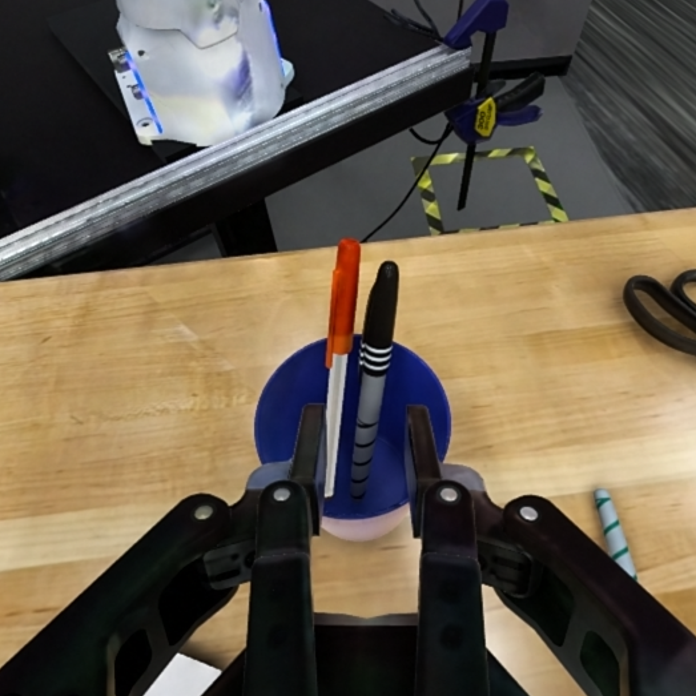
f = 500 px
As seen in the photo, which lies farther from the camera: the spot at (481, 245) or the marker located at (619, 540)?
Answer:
the spot at (481, 245)
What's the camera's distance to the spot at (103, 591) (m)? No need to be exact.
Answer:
roughly 0.10 m
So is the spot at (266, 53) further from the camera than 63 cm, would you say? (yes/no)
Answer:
no
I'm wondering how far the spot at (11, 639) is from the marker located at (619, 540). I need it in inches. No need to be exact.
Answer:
roughly 12 in
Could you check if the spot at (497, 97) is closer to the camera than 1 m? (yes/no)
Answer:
yes
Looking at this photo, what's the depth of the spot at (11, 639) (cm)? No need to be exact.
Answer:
roughly 26 cm
